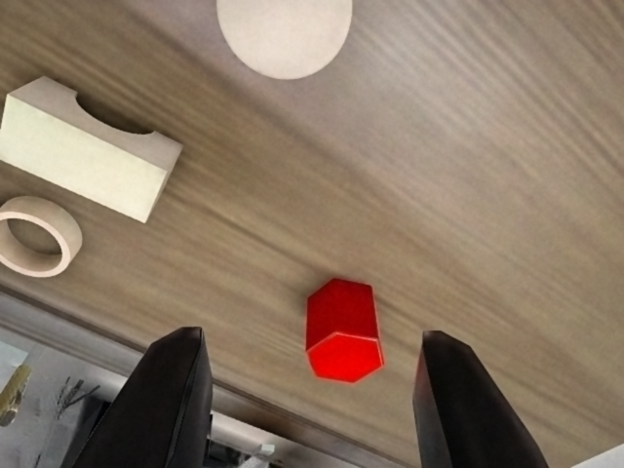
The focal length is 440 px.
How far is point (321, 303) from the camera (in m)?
0.24
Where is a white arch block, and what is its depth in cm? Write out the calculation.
Pixel: (36, 123)
Endpoints: (63, 188), (96, 119)
Apparent size = √((96 − 63)² + (188 − 119)²) = 76 px
Actual size ≈ 3.1 cm
Depth = focal length × actual size / apparent size = 440 × 3.1 / 76 = 17.9 cm
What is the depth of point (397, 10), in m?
0.17
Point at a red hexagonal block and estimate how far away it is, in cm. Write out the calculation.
Pixel: (341, 308)
Endpoints: (333, 277), (348, 382)
Apparent size = √((348 − 333)² + (382 − 277)²) = 106 px
Actual size ≈ 5.6 cm
Depth = focal length × actual size / apparent size = 440 × 5.6 / 106 = 23.2 cm
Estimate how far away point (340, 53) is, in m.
0.18
